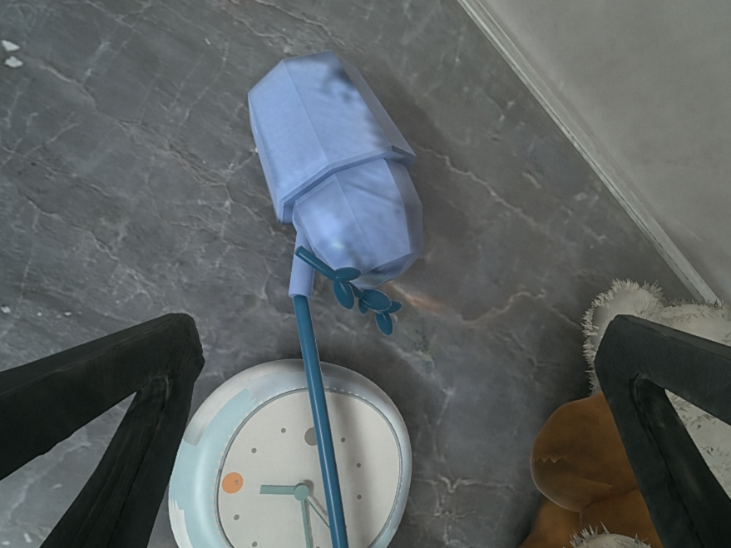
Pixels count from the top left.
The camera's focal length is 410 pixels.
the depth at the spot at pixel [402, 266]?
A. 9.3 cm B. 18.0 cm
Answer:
B
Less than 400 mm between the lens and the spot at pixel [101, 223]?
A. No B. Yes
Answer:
B
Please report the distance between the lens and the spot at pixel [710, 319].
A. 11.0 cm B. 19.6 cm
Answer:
B
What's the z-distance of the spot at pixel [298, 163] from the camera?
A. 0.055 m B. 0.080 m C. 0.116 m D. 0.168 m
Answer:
D
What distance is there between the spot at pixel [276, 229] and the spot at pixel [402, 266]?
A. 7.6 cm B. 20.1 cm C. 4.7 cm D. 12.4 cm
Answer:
A
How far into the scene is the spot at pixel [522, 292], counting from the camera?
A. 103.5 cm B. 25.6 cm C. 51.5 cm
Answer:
B
